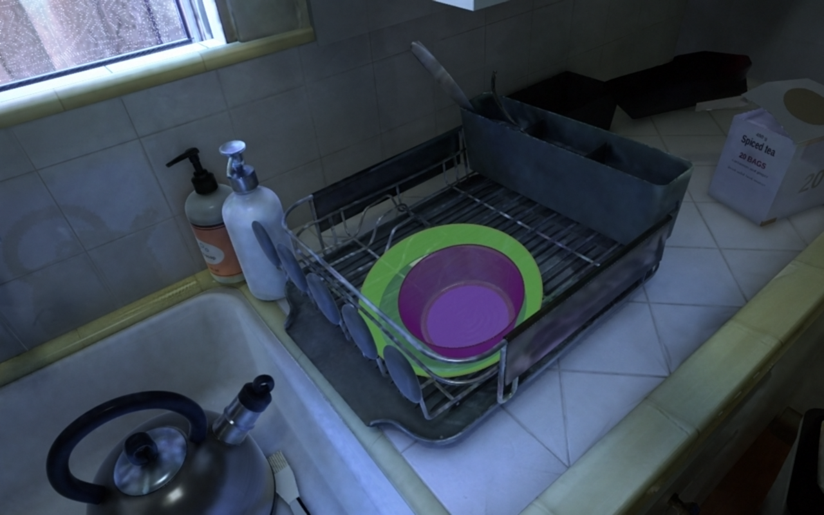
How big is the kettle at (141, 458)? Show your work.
Actual size ≈ 5.8 cm
Opposite edges: (122, 451), (178, 472)
Size in pixels = √((178 - 122)² + (472 - 451)²) = 60 px
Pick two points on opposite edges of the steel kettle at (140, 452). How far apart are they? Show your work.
Actual size ≈ 21.5 cm
Opposite edges: (48, 452), (263, 452)
Size in pixels = 263 - 48 = 215 px
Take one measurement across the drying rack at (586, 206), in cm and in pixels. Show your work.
Actual size ≈ 43.7 cm
Opposite edges: (314, 365), (600, 128)
Size in pixels = √((600 - 314)² + (365 - 128)²) = 371 px
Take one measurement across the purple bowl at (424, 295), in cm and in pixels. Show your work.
Actual size ≈ 11.8 cm
Opposite edges: (420, 340), (505, 255)
Size in pixels = √((505 - 420)² + (340 - 255)²) = 120 px
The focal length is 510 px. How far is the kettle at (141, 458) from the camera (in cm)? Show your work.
Depth = focal length · actual size / size in pixels = 510 · 5.8 / 60 = 49.3 cm
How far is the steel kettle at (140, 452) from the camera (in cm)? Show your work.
Depth = focal length · actual size / size in pixels = 510 · 21.5 / 215 = 51.0 cm
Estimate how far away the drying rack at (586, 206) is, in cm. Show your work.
Depth = focal length · actual size / size in pixels = 510 · 43.7 / 371 = 60.1 cm
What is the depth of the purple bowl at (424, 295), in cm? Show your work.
Depth = focal length · actual size / size in pixels = 510 · 11.8 / 120 = 50.1 cm
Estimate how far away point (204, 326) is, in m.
0.717
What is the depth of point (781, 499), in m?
0.897
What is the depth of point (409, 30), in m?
0.736
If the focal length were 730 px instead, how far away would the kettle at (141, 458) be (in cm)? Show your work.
Depth = focal length · actual size / size in pixels = 730 · 5.8 / 60 = 70.6 cm
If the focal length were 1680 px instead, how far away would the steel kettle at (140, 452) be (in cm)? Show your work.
Depth = focal length · actual size / size in pixels = 1680 · 21.5 / 215 = 168.0 cm
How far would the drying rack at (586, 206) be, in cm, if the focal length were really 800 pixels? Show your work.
Depth = focal length · actual size / size in pixels = 800 · 43.7 / 371 = 94.2 cm
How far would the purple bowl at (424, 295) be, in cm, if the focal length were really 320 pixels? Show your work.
Depth = focal length · actual size / size in pixels = 320 · 11.8 / 120 = 31.5 cm
